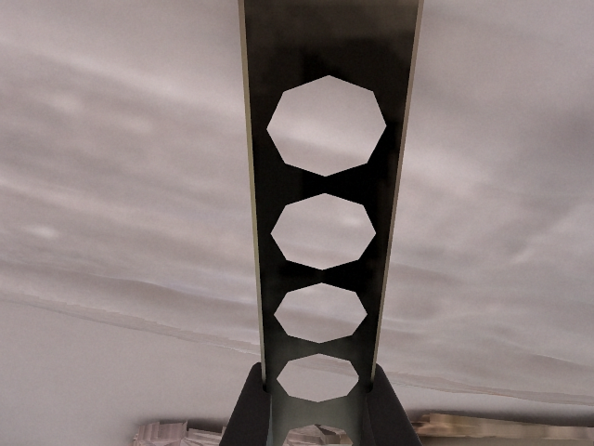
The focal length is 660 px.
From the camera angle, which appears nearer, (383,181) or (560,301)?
(383,181)

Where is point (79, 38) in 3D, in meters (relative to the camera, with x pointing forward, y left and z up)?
(0.114, 0.037, 0.032)

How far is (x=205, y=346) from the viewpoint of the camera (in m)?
0.243

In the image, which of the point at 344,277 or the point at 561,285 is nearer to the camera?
the point at 344,277

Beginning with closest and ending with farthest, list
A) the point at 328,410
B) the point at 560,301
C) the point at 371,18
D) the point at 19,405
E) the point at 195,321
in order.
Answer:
1. the point at 371,18
2. the point at 328,410
3. the point at 560,301
4. the point at 195,321
5. the point at 19,405

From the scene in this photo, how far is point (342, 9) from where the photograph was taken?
0.060 metres

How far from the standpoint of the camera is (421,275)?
0.582 ft

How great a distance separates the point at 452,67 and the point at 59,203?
0.098 meters

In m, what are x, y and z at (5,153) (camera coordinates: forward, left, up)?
(0.142, 0.063, 0.015)

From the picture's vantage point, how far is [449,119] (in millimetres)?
124

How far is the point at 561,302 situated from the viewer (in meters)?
0.186

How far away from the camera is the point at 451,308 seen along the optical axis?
191 mm

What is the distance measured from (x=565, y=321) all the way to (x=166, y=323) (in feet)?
0.399

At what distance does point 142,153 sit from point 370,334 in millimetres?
70

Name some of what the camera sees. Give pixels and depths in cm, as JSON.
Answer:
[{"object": "metal bracket", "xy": [309, 42], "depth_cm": 6.2}]

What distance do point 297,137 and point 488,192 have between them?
4.5 cm

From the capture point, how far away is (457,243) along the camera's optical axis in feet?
0.525

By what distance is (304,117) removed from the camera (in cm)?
12.6
